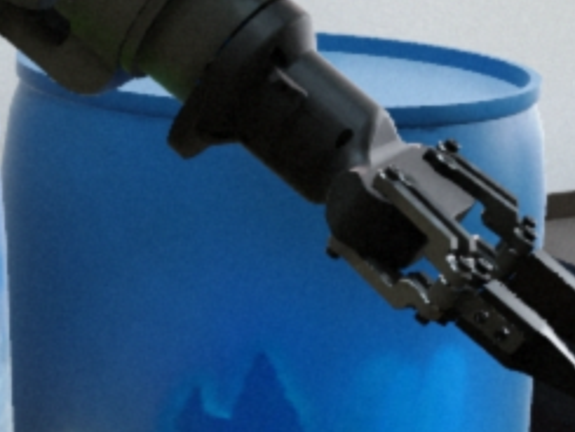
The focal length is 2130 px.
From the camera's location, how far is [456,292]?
0.81 metres

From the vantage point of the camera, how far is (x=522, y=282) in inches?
34.52

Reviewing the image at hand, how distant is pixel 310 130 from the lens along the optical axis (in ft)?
2.77

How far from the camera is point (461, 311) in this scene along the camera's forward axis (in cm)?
81.6
